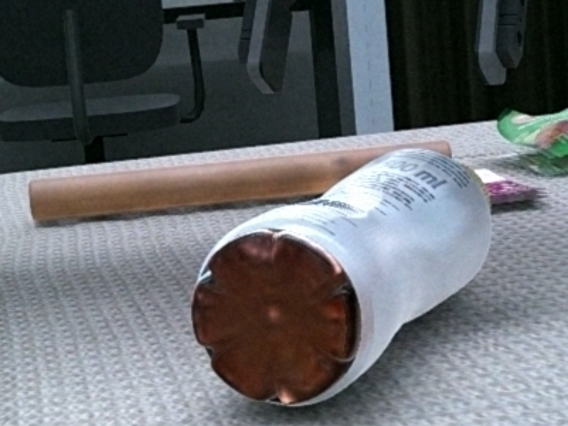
Which one's further back, the brown wooden rolling pin at column 306, row 180 or the white bottle at column 282, row 326?

brown wooden rolling pin

which one is more distant the spot at column 172, row 314 or the spot at column 510, row 423

spot at column 172, row 314

the depth at the spot at column 495, row 24? Report lengths in metres. Number only.

0.589

Guess how far the spot at column 216, row 248 is from the lens. Report lengths in metres. Number only.

0.497

What's the depth to the spot at column 67, row 321? Report lengths in metres. Number only.

0.651

Can you tell how far the spot at column 288, row 363 is from the camera? Report lengths in metres. Number only.

0.489

In this picture, how far from the camera is the spot at column 479, row 23? Report lengths in metres. Number only.

0.591

